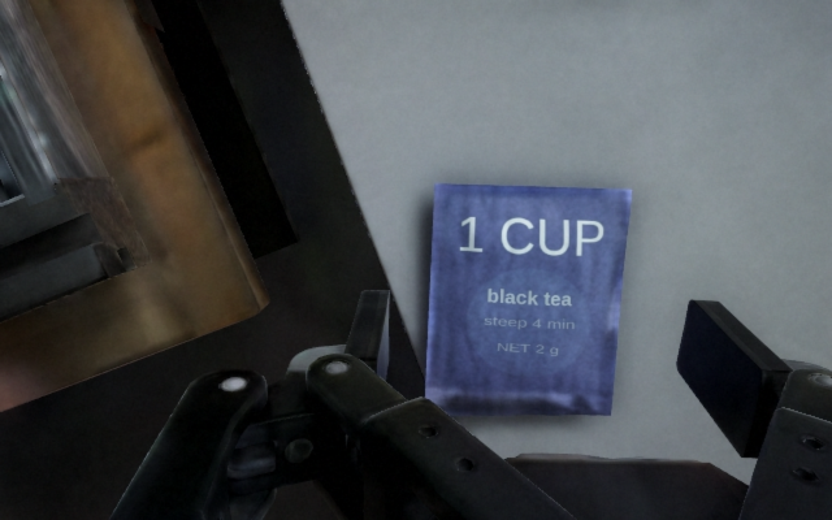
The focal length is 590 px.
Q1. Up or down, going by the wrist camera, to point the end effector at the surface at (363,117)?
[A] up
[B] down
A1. A

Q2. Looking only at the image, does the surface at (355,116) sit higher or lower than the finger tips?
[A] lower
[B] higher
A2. B

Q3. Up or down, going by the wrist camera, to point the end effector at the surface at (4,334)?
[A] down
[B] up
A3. A

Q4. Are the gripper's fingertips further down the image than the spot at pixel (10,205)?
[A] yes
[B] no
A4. A

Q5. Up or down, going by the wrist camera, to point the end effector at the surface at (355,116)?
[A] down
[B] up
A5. B

